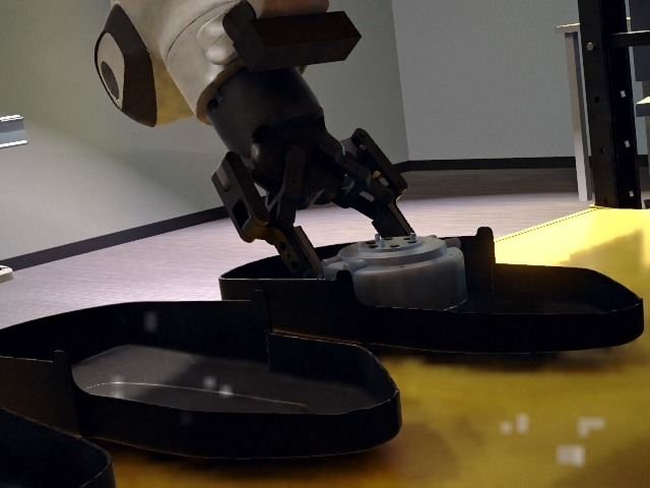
Between pixel x=619, y=29 and pixel x=555, y=309, the more distant from the lens is pixel x=619, y=29.
From the camera's viewpoint, the farther of pixel x=240, y=222 and pixel x=353, y=449 is pixel x=240, y=222.
Of pixel x=265, y=378 and pixel x=253, y=418, the camera is farther from pixel x=265, y=378.
In camera coordinates, pixel x=174, y=112 has a depth of 100.6 cm.
